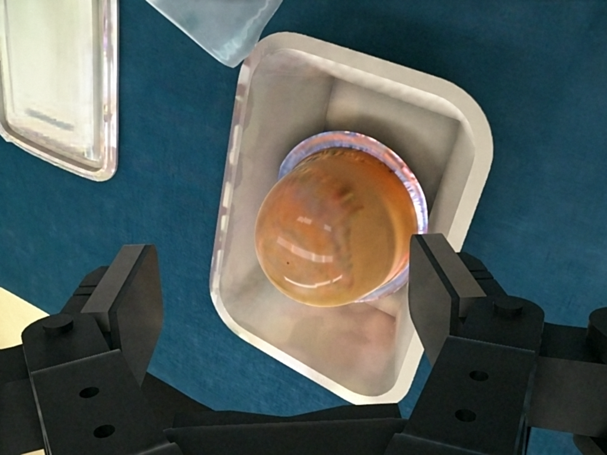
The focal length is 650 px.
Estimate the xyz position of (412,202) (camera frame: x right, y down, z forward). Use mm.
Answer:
(52, -12, 309)

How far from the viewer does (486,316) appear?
109 mm

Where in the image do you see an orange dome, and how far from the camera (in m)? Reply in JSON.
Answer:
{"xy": [357, 227], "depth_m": 0.282}

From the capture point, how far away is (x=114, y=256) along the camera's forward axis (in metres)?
0.48

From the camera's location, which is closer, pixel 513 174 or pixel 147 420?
pixel 147 420

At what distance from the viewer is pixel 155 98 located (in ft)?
1.34

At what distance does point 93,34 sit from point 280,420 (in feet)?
1.24

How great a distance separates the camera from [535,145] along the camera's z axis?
0.30 metres

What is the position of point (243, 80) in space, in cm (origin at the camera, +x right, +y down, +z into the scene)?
(-2.8, -7.0, 30.5)

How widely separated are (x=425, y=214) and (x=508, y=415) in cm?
23.6

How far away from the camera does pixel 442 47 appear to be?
30.2cm

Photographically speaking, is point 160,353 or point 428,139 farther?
point 160,353

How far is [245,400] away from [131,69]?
240 mm

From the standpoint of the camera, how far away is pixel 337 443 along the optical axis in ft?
0.27

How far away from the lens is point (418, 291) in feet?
0.48

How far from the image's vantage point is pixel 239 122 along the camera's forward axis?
1.033ft

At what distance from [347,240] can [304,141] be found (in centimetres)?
7.2

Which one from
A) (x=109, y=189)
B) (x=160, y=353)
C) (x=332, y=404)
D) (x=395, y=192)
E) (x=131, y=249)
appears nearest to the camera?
(x=131, y=249)
